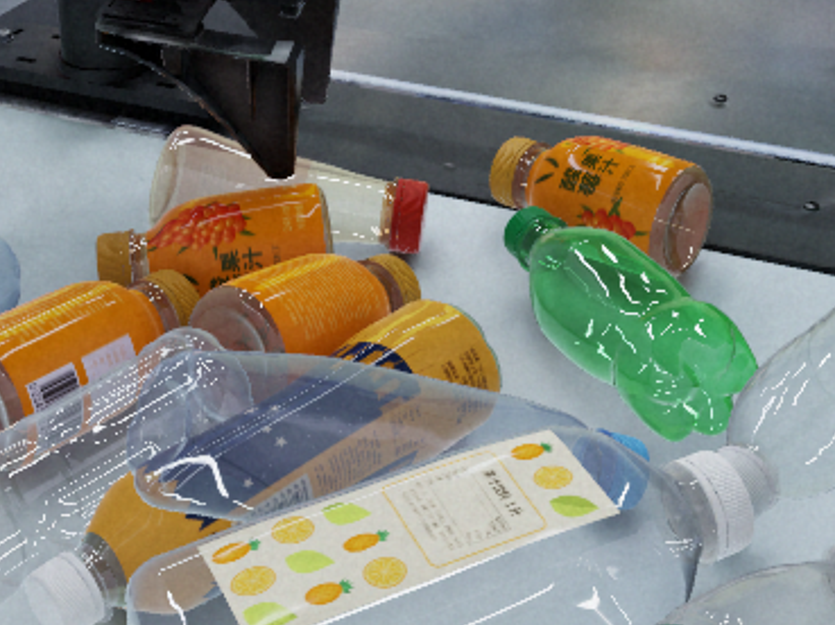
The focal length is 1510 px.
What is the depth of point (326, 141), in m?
0.966
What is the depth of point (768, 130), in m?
0.985
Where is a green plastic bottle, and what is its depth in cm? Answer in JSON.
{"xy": [591, 300], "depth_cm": 70.7}
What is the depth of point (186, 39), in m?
0.732
